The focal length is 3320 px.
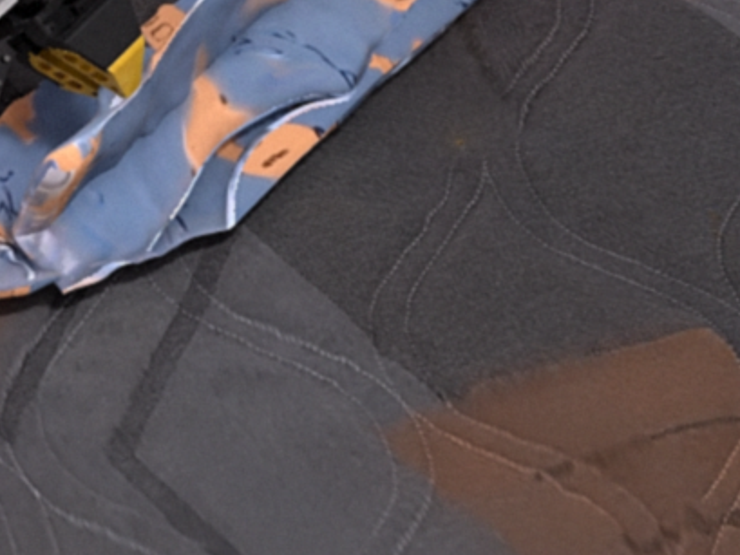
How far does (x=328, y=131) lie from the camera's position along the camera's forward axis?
226.0 cm

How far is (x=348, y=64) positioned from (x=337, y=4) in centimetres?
4.3

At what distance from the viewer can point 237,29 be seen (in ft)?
7.320

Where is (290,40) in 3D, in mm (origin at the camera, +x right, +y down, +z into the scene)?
(-54, -161, 2250)

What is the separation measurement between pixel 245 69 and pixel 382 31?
113 millimetres

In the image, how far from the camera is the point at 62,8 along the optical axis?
2071mm

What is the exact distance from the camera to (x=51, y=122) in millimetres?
2249

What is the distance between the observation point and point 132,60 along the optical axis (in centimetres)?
208.7

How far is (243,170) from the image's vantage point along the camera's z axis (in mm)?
2216

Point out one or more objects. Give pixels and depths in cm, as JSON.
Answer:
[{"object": "blue patterned pants", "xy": [216, 55], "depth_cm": 222.7}]

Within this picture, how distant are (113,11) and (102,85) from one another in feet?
0.169

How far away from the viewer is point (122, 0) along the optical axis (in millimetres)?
2082

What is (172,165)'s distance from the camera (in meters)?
2.194

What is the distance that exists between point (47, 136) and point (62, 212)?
11.4cm

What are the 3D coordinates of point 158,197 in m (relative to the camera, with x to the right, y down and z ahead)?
(-0.139, -0.052, 2.176)
